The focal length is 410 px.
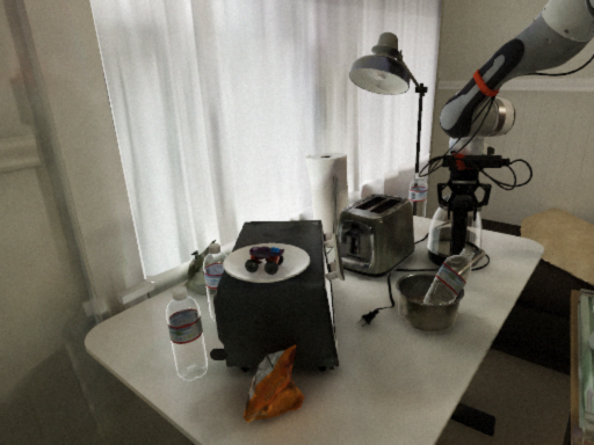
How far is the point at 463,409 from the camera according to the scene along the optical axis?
5.315 ft

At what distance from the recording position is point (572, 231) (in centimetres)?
206.7

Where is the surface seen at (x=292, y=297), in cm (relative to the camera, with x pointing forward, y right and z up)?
(75.9, -0.8, -13.9)

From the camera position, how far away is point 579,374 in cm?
79.0

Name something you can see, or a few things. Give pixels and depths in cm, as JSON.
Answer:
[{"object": "white paper towel roll", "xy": [333, 167], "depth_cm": 136.3}, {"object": "desk lamp", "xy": [381, 72], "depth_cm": 139.2}, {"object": "water bottle", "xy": [192, 351], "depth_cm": 79.9}, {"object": "silver pot", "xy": [411, 306], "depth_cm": 93.4}, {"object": "orange snack bag", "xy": [272, 376], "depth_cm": 73.2}, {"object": "empty plastic bottle", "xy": [454, 281], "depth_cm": 94.1}]

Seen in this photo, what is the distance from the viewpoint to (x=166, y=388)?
2.656 feet

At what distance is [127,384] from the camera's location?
83.6cm

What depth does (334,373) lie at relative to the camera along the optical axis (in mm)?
829

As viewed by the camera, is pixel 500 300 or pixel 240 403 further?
pixel 500 300

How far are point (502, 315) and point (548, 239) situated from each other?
1.215m

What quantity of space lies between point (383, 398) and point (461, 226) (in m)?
0.553

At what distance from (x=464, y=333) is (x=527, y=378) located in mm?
1156

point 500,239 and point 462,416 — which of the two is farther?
point 462,416

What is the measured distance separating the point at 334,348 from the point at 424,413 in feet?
0.632

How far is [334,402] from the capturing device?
0.759 m

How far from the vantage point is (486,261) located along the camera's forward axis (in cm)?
125.3

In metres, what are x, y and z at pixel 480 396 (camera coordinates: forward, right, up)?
(1.712, 0.770, -0.731)

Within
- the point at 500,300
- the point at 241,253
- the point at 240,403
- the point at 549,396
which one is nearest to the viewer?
the point at 240,403
